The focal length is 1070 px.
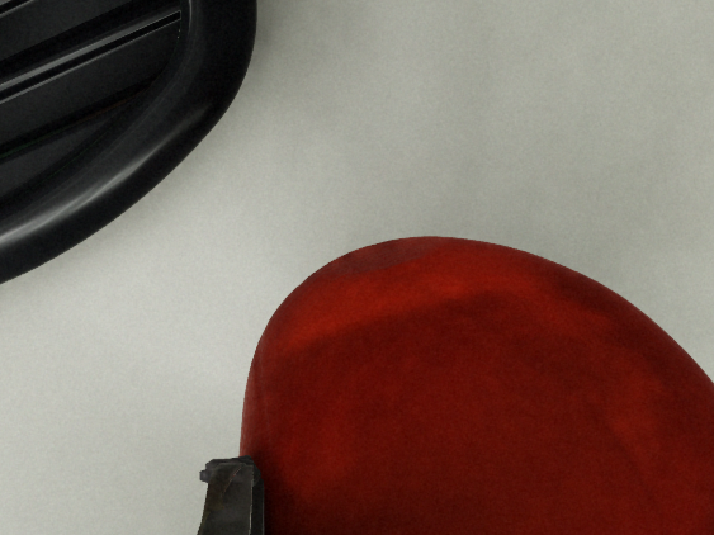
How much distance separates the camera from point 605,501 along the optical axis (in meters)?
0.143

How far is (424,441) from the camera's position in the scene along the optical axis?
14.4 cm

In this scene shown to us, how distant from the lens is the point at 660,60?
9.90 inches

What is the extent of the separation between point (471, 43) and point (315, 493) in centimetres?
13.4

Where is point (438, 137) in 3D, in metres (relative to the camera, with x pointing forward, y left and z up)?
(0.252, -0.018, 0.030)

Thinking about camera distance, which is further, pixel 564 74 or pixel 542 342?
pixel 564 74

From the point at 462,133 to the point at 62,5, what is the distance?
0.318 ft

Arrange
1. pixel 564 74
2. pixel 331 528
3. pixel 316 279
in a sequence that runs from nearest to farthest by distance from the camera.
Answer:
pixel 331 528, pixel 316 279, pixel 564 74

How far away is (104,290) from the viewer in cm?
25.5

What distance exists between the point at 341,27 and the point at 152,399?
0.331 ft

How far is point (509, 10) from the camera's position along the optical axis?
0.247m

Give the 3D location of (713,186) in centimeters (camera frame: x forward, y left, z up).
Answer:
(25.8, -8.1, 1.9)

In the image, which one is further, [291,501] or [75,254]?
[75,254]

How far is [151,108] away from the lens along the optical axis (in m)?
0.214

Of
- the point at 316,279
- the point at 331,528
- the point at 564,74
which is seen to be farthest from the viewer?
the point at 564,74

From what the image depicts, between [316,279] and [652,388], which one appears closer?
[652,388]

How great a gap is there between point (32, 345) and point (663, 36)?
16.5 centimetres

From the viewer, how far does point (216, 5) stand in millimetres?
211

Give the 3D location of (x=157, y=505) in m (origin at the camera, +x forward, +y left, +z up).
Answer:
(0.267, 0.050, -0.060)

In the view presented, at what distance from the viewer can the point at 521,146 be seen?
0.832ft

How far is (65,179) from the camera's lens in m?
0.217

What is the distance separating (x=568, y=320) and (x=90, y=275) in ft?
0.450
